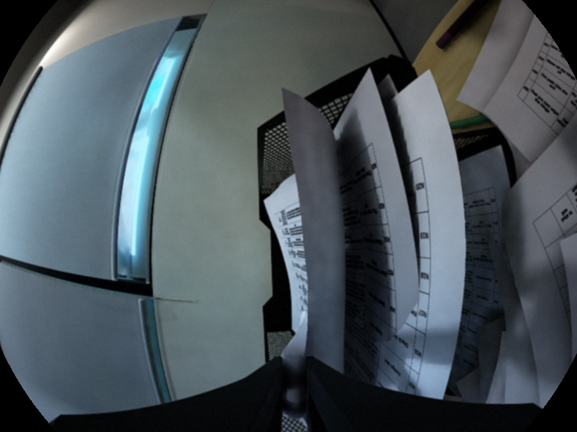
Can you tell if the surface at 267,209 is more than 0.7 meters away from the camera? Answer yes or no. no
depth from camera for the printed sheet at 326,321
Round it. approx. 0.09 meters
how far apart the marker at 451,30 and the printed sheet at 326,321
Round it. approx. 0.29 meters
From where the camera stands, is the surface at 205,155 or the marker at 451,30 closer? the marker at 451,30
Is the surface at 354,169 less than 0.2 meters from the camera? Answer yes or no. yes
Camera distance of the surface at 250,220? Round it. approx. 0.52 meters
